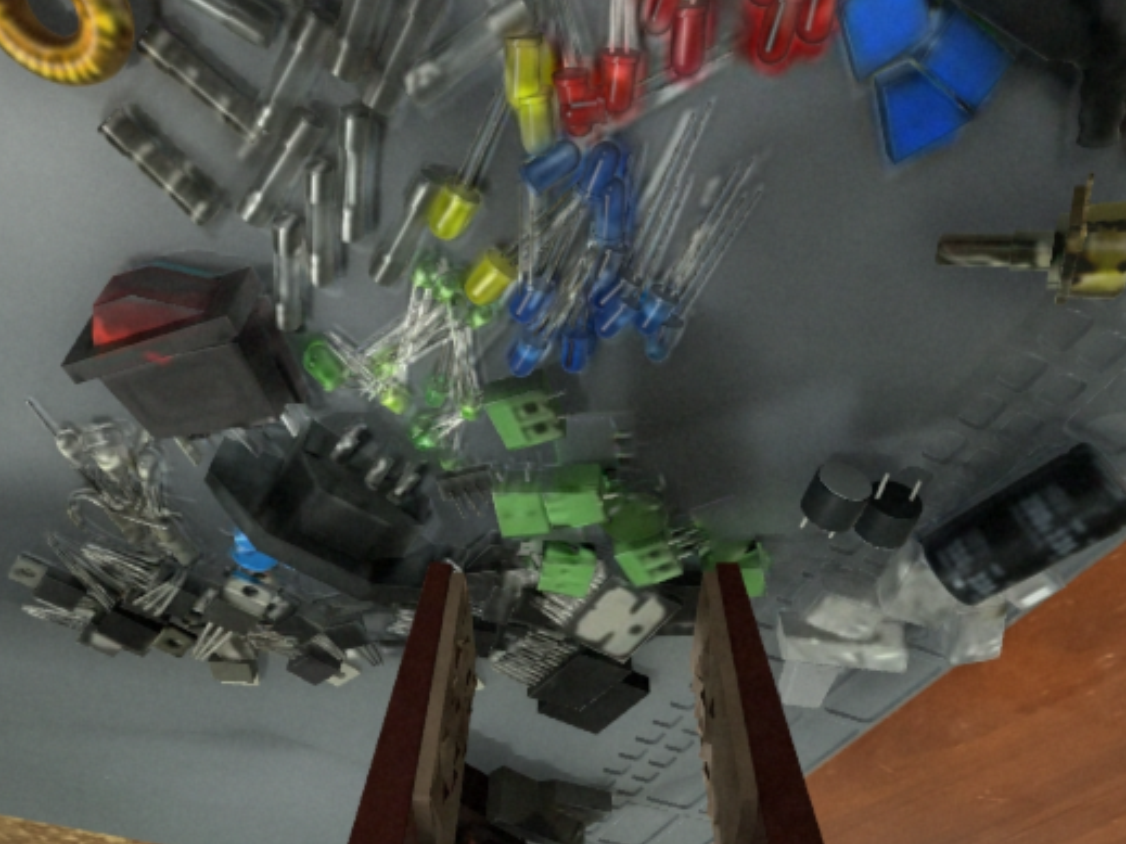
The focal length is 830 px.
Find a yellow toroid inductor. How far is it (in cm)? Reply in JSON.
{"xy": [55, 53], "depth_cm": 11.4}
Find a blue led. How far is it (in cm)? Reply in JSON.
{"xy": [528, 354], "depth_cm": 14.9}
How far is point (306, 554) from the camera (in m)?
0.161
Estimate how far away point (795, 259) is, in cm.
14.2
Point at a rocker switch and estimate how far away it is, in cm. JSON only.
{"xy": [209, 359], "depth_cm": 14.1}
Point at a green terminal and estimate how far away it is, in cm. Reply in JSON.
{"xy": [515, 406], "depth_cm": 15.4}
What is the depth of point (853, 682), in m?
0.227
